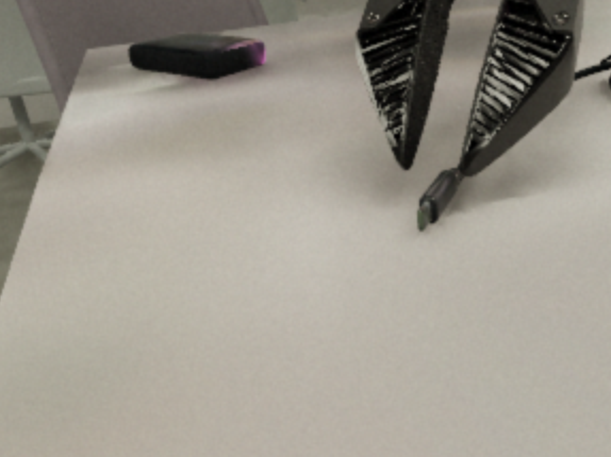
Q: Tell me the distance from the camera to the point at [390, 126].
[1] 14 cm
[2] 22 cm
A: [2] 22 cm
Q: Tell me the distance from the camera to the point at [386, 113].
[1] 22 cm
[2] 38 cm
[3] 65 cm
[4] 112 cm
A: [1] 22 cm
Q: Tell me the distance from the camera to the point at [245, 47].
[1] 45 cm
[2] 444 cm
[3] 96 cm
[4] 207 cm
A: [1] 45 cm
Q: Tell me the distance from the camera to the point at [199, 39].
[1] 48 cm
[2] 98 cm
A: [1] 48 cm
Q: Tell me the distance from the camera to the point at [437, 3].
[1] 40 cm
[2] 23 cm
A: [2] 23 cm
